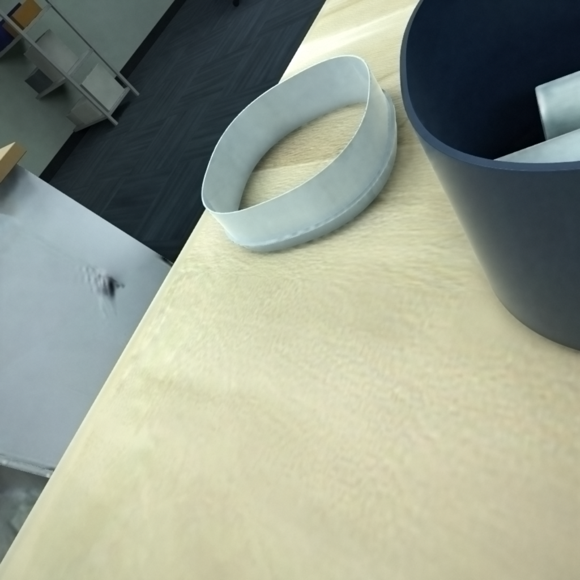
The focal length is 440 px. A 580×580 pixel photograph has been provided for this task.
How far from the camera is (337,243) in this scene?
25.4 cm

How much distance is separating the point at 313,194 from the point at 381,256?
5.1 cm

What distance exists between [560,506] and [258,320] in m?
0.166

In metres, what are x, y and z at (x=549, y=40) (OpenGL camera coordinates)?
(0.109, 0.104, -0.183)

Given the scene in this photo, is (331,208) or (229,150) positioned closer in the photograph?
(331,208)

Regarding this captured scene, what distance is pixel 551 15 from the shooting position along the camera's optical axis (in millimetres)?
176

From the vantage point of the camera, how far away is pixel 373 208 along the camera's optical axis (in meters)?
0.253

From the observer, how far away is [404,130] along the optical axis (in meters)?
0.276

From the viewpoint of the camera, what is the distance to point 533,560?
132 mm

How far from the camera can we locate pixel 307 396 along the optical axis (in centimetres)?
20.9

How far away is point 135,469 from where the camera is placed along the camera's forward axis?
24.7 cm

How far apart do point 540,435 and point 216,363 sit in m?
0.168

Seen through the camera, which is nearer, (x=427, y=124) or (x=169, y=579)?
(x=427, y=124)

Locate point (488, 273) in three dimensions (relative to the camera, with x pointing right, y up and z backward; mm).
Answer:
(72, 6, -158)

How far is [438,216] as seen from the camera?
0.732 feet

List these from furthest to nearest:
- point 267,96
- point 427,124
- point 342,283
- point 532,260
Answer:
point 267,96 → point 342,283 → point 427,124 → point 532,260

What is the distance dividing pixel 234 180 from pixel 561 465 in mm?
277

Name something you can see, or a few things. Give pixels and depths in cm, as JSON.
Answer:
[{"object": "light grey ring", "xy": [239, 150], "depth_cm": 34.3}]
